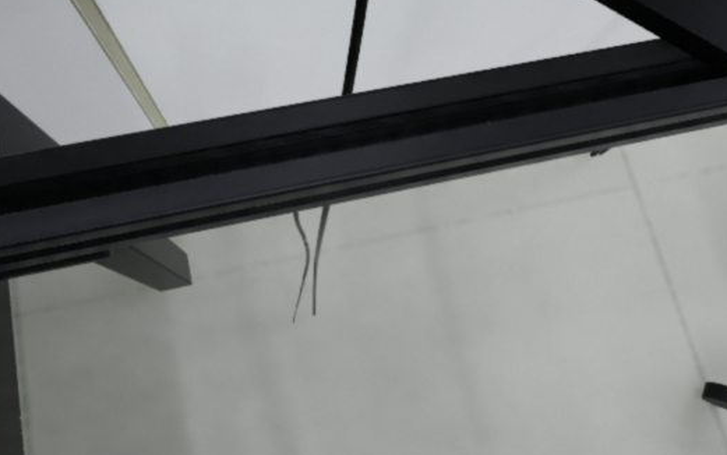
**Question:** Find the real distance, not the image one, between the point at (177,179) and the point at (395,120). In centimetres, please. Round it.
**Answer:** 5 cm

**Question:** Measure the straight-line distance from the point at (427,83) to the point at (20,237). In centimetres, please. Round it.
**Answer:** 9 cm

**Question:** How far are the point at (339,184) and the point at (55,193) from each other, in centimetres? Round it.
**Answer:** 6 cm

**Question:** Between the point at (427,83) and the point at (716,124), which is nearer the lens?
**Answer:** the point at (427,83)

**Question:** If I'm looking through this camera, how far away is the point at (339,184), in centimetres? Round it.
**Answer:** 12 cm

**Question:** Looking at this photo, what's the depth of the point at (55,193), in centimetres? Round it.
**Answer:** 12 cm

**Question:** Could you estimate how far the point at (395,120) is from the camera, in centimetres? Round it.
**Answer:** 13 cm

**Question:** distance from camera to the point at (20,237), in centimetres? Round it.
**Answer:** 11 cm

